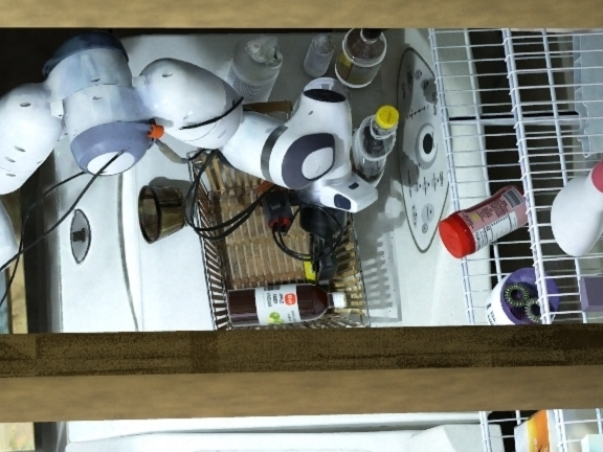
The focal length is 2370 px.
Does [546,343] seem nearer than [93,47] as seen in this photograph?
Yes

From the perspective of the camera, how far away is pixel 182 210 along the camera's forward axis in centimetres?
384.3

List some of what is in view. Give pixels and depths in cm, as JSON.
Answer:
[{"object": "brown cup", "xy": [153, 215], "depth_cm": 389.8}, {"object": "slatted basket", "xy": [244, 280], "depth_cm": 388.2}, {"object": "dark bottle", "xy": [283, 311], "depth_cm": 380.9}, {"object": "red container", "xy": [490, 224], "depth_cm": 357.9}]

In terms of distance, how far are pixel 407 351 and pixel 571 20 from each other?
42.8 centimetres

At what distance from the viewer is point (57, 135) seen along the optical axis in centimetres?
339.9

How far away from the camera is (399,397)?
2.25 m

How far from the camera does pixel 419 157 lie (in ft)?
12.86

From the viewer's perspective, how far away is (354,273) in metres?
3.83

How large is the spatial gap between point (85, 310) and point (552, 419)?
34.27 inches

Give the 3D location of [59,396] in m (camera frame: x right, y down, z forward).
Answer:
(-0.221, 0.155, 2.161)

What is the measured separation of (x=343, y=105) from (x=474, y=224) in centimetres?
30.0

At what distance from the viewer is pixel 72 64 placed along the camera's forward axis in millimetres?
3390

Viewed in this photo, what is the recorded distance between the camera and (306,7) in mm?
2373

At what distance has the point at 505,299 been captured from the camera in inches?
138.52

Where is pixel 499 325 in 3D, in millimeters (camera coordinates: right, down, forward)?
(182, 91, 2172)

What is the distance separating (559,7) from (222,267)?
1551 mm

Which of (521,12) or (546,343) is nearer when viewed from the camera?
(546,343)

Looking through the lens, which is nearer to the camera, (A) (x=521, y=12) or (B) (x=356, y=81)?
(A) (x=521, y=12)
